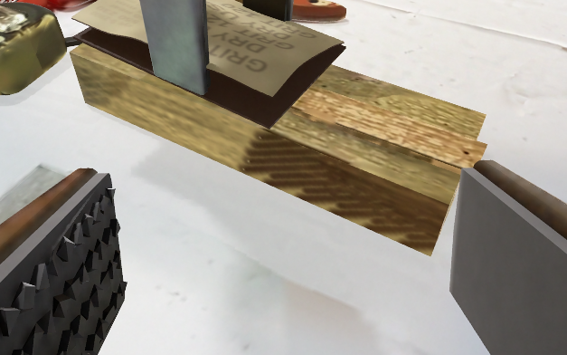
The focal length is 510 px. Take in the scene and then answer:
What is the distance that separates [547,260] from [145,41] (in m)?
0.19

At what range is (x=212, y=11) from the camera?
23.4cm

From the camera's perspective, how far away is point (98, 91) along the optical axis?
29.1 centimetres

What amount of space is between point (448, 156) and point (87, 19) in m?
0.17

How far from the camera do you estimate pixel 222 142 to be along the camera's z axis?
0.26m

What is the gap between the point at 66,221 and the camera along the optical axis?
69 mm

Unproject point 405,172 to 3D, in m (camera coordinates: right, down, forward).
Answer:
(0.052, -0.002, 0.218)

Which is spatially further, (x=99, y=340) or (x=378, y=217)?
(x=378, y=217)

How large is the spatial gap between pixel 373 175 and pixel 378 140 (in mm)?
20

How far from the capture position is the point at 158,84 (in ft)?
0.86

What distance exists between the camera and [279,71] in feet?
0.66

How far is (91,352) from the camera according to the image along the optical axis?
0.08 metres

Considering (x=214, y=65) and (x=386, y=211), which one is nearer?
(x=214, y=65)

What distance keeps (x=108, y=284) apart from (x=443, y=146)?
177 mm

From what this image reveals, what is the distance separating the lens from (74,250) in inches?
2.81

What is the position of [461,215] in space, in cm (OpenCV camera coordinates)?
(3.1, 0.7, 8.9)
